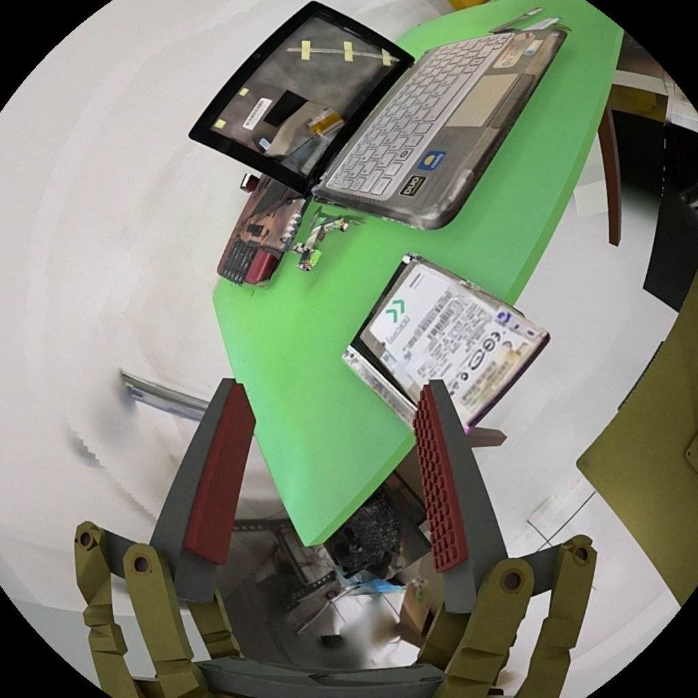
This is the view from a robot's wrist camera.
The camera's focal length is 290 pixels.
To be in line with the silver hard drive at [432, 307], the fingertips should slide 52 mm to the right.
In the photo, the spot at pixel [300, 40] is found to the left of the gripper.
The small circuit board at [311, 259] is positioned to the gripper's left.
